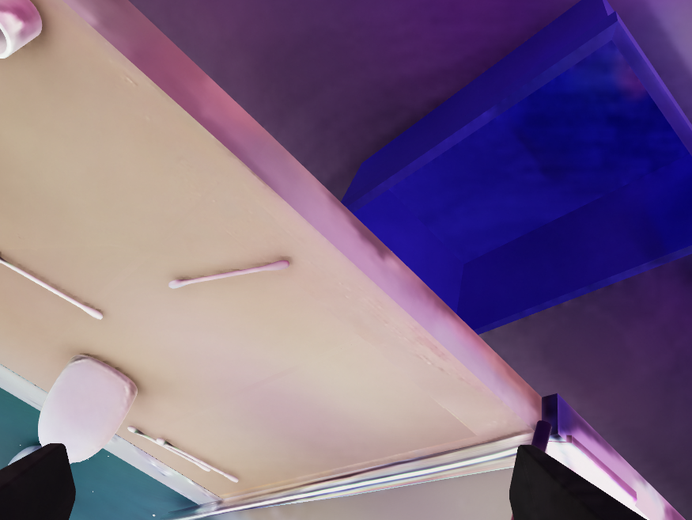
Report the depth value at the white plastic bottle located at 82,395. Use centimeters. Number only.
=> 33.5
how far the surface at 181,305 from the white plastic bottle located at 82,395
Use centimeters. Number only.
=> 10.6
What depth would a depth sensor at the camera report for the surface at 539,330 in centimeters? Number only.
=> 136.3
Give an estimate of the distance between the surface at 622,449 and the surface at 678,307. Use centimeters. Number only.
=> 60.2
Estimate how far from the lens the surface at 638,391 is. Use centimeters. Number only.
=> 142.5
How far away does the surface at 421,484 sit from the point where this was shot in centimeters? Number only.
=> 32.2
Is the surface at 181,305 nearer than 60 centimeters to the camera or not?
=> Yes.
